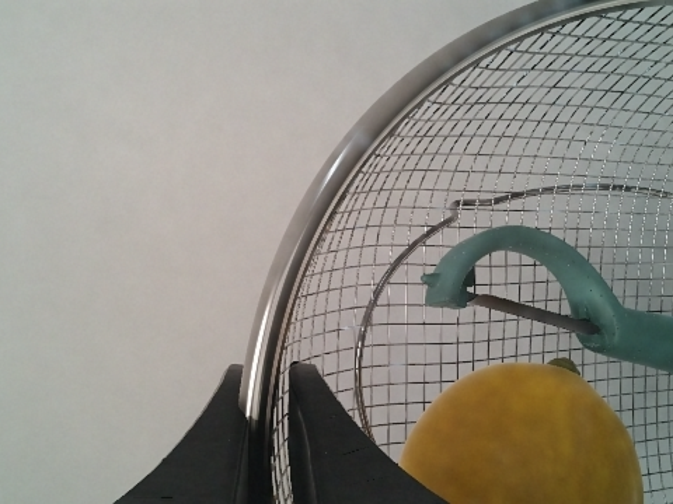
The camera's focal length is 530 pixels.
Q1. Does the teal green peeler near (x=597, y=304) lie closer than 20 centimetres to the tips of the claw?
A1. yes

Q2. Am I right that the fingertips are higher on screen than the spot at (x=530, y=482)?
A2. yes

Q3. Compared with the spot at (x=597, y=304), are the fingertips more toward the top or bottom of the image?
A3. bottom

